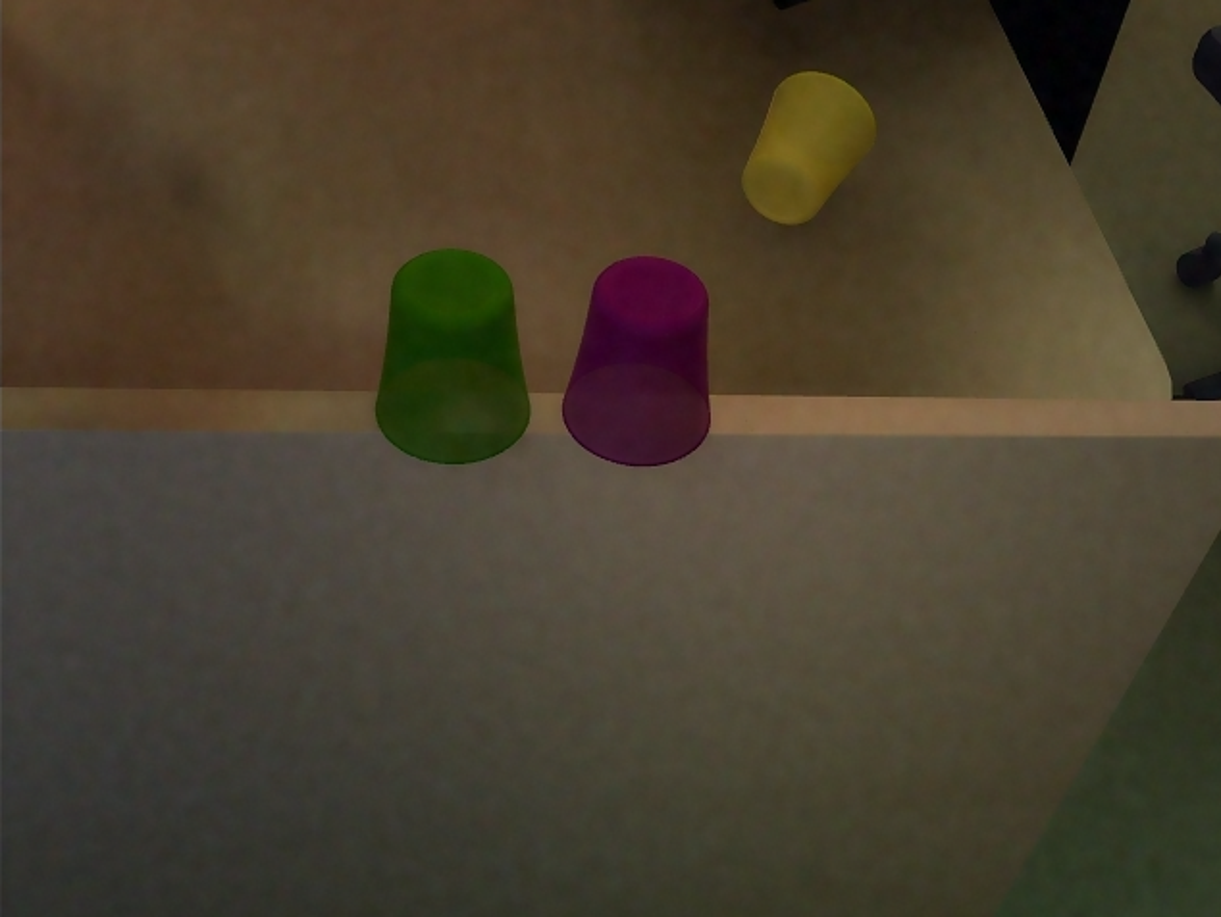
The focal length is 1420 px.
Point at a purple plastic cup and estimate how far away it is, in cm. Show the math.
Pixel: (648, 340)
Endpoints: (636, 256), (636, 465)
Apparent size = 465 − 256 = 209 px
Physical size ≈ 10.3 cm
Distance from the camera = focal length × physical size / apparent size = 1420 × 10.3 / 209 = 70.0 cm
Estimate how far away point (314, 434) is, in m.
0.697
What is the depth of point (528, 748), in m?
0.933
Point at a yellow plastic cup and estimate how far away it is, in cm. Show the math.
Pixel: (804, 120)
Endpoints: (751, 204), (850, 86)
Apparent size = √((850 − 751)² + (204 − 86)²) = 154 px
Physical size ≈ 10.3 cm
Distance from the camera = focal length × physical size / apparent size = 1420 × 10.3 / 154 = 95.0 cm
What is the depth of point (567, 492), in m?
0.752
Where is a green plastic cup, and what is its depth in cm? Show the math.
Pixel: (467, 386)
Endpoints: (453, 248), (453, 464)
Apparent size = 464 − 248 = 216 px
Physical size ≈ 10.3 cm
Distance from the camera = focal length × physical size / apparent size = 1420 × 10.3 / 216 = 67.7 cm
